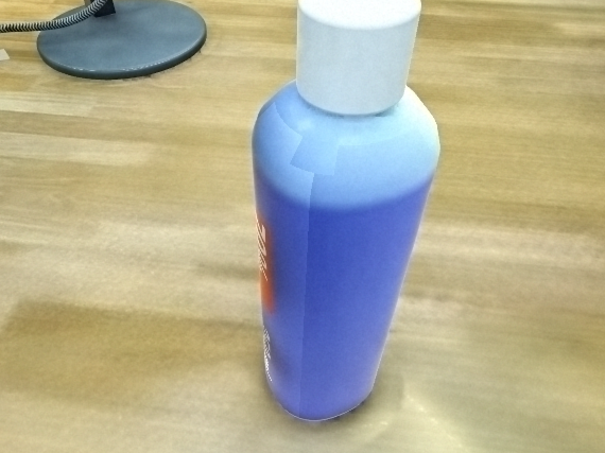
**Question:** How far from the camera would you say the purple bottle at (330,250) is? Reply in plain English.
**Answer:** The camera is 132 millimeters from the purple bottle at (330,250).

**Question:** How far is the desk lamp at (162,40) from me, looking through this camera? Reply in plain English.
**Answer:** Close to 453 millimeters.

**Question:** At what distance from the camera does the spot at (314,207) appear? Reply in plain English.
**Answer:** 122 millimeters.

**Question:** Estimate, in the real 3D scene, the distance from the spot at (594,127) to the purple bottle at (330,250). Reply in plain English.
**Answer:** I get 331 millimeters.

**Question:** What's the distance between the spot at (160,166) and the desk lamp at (162,40)? Reply in plain English.
**Answer:** Somewhere around 168 millimeters.

